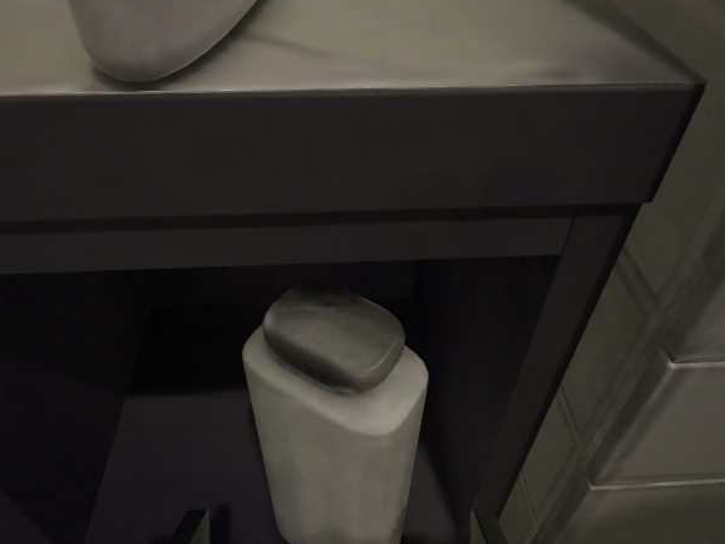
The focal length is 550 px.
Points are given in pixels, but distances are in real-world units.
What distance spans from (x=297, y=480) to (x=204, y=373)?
7.52 inches

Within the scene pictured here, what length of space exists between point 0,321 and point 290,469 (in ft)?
0.495

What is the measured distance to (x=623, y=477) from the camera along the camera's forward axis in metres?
0.197

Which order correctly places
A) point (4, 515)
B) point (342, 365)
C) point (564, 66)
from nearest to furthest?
point (564, 66)
point (342, 365)
point (4, 515)

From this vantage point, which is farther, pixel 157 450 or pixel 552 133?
pixel 157 450

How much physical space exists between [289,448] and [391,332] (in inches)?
3.03

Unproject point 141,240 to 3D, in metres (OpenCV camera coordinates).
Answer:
(-0.062, -0.009, 0.154)

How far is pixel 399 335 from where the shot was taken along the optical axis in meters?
0.198

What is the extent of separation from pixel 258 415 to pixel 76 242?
0.375 feet

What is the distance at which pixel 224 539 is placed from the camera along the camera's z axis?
332 millimetres

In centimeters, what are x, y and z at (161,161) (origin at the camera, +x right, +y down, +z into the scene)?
(-4.9, -2.7, 13.2)

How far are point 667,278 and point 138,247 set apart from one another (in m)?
0.148

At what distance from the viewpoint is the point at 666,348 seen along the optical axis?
15.5 cm

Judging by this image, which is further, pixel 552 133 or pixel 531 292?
pixel 531 292

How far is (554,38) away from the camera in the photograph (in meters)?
0.147

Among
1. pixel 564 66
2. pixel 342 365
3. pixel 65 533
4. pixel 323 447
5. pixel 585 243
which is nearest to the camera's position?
pixel 564 66

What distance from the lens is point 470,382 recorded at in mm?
290

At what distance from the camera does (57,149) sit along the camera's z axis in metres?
0.128

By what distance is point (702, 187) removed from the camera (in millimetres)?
134

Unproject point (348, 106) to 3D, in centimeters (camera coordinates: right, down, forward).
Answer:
(-0.3, -3.8, 12.6)

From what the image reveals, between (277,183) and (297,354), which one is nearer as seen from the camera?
(277,183)

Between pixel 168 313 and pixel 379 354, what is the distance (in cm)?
31.9

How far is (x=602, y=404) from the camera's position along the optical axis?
188 mm
